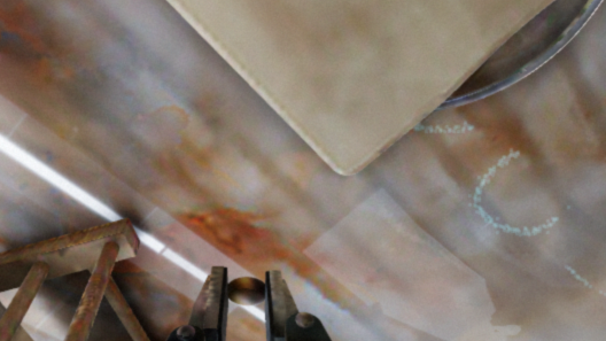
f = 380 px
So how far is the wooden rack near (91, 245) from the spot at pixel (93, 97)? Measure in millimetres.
84

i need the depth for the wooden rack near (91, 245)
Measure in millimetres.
203

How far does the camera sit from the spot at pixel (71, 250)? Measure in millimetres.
202

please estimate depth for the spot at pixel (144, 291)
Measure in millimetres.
245

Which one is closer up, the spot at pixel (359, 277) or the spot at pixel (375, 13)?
spot at pixel (375, 13)

